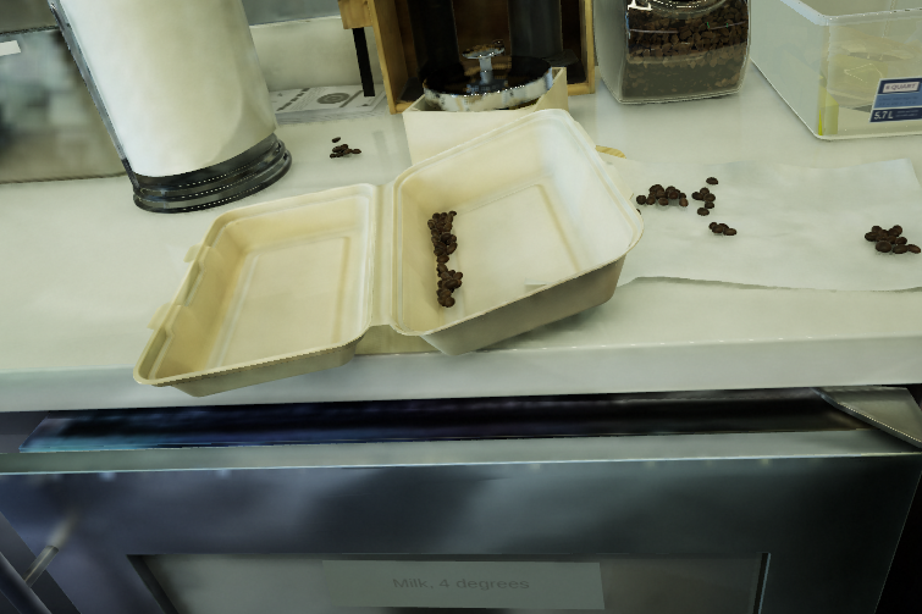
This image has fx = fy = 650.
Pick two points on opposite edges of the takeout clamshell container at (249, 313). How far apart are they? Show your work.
Actual span ≈ 31.4 cm
Edge pixels: (145, 346), (631, 190)
Span in the image = √((631 − 145)² + (346 − 190)²) = 510 px
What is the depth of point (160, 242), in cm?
58.8
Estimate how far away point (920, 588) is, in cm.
51.1
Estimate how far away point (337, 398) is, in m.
0.432
